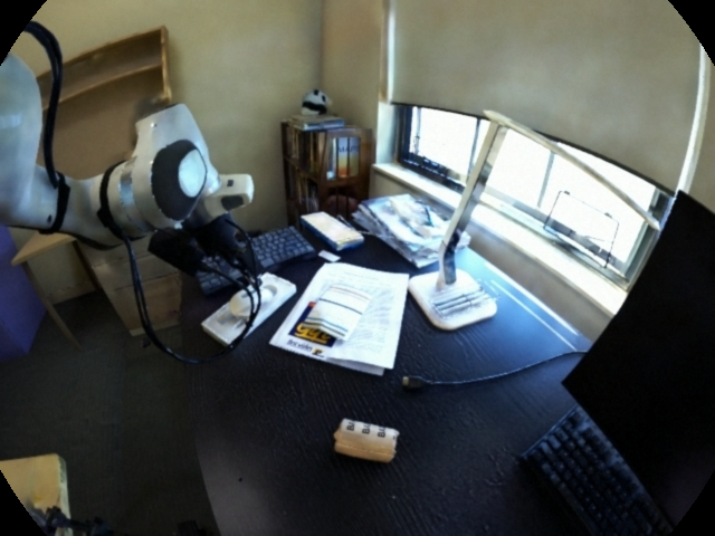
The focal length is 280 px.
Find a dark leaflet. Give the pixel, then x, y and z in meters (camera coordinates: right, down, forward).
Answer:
[307,340], at (-0.093, 0.135, 0.512)

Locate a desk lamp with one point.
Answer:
(492, 149)

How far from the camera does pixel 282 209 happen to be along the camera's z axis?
7.054 feet

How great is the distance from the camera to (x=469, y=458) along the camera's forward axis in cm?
32.7

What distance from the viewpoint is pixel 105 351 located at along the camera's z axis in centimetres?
118.6

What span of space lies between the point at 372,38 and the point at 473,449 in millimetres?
1578

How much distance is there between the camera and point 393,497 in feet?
0.938

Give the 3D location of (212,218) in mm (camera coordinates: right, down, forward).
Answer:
(-211, -72, 372)

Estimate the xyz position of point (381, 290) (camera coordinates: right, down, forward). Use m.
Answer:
(0.054, 0.052, 0.637)

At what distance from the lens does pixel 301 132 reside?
5.275 ft

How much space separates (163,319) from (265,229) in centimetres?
109.1

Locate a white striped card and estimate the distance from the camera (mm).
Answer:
(327, 314), 555 mm

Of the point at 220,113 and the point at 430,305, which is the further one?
the point at 220,113

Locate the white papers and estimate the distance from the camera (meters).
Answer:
(382, 335), 0.525 meters

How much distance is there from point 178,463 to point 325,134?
161.2 cm

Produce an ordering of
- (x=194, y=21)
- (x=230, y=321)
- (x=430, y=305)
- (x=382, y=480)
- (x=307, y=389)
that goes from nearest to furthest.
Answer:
(x=382, y=480) < (x=307, y=389) < (x=230, y=321) < (x=430, y=305) < (x=194, y=21)

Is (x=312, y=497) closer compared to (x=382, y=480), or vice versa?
(x=312, y=497)

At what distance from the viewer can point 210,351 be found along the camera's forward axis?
1.562 ft

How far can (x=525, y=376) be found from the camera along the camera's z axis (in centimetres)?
43.9

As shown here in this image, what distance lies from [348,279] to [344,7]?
163.0 centimetres

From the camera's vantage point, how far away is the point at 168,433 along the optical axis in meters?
0.900

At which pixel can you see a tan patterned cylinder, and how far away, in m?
[380,437], 0.321 m
